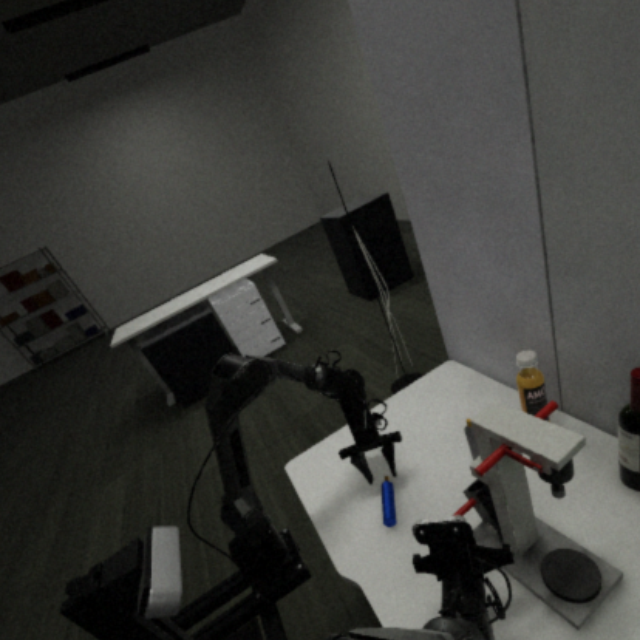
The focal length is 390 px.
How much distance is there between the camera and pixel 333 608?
1.329 m

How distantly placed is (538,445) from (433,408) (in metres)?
0.605

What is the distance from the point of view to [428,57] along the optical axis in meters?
0.759

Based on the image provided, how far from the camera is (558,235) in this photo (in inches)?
25.80

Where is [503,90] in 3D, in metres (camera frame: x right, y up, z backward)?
(0.288, 0.331, -0.643)

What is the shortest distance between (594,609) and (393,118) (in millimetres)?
980

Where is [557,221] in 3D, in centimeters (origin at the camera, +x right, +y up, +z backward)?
(39.5, 14.4, -64.8)

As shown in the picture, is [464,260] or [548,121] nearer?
[548,121]

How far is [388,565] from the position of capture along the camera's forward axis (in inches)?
26.18

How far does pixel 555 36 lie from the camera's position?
1.791 ft

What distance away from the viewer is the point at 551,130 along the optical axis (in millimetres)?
599

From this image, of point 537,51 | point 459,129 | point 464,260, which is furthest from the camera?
point 464,260

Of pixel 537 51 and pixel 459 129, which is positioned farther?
pixel 459 129

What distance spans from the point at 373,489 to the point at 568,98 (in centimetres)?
77.7

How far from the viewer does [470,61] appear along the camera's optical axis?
0.678 metres

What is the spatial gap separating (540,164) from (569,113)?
0.268 ft

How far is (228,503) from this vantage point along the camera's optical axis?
0.689 m

